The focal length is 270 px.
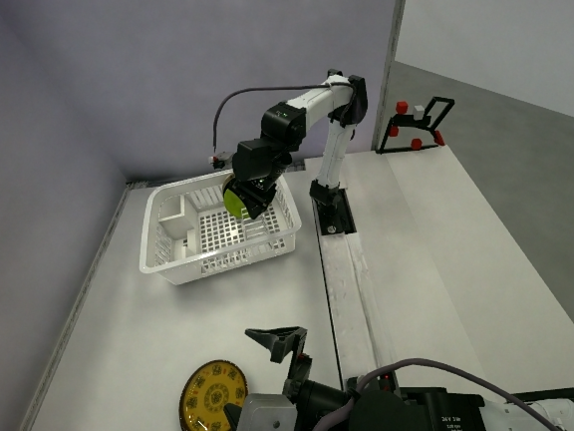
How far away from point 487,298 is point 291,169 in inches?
31.77

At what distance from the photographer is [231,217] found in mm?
966

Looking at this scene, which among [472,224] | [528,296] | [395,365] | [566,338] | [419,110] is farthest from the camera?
[419,110]

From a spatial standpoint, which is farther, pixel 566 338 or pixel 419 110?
pixel 419 110

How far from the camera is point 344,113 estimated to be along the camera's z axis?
674 mm

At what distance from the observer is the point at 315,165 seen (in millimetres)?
1104

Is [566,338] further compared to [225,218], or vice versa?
[225,218]

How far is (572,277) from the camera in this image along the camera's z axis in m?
1.417

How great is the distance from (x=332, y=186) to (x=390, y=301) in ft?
1.203

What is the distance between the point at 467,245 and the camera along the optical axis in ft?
2.600

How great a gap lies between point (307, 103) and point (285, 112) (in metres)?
0.056

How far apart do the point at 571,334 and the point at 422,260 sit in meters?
0.378

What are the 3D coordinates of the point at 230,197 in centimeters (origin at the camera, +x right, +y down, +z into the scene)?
(-18.0, -6.2, 90.7)

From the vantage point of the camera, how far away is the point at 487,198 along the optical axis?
6.021 ft

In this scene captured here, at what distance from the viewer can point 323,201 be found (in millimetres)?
824

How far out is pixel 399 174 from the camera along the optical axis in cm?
101.7

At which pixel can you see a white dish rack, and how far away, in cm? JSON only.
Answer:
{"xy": [167, 204], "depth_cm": 93.1}

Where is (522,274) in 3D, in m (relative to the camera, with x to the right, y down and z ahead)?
(0.677, 0.169, 0.715)
